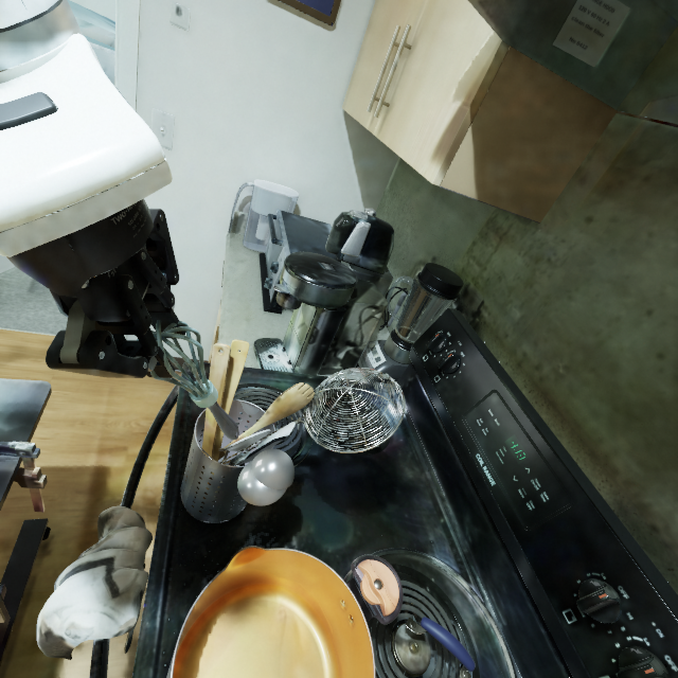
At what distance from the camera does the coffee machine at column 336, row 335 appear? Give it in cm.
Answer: 98.9 cm.
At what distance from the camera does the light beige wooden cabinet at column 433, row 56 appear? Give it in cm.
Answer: 80.1 cm.
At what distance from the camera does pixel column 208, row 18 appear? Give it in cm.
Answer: 116.6 cm.
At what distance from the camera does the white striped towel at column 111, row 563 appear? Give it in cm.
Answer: 57.2 cm.
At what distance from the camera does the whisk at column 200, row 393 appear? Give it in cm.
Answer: 36.4 cm.
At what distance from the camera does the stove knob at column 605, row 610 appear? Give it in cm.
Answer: 49.4 cm.
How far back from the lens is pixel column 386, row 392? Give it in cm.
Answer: 105.3 cm.
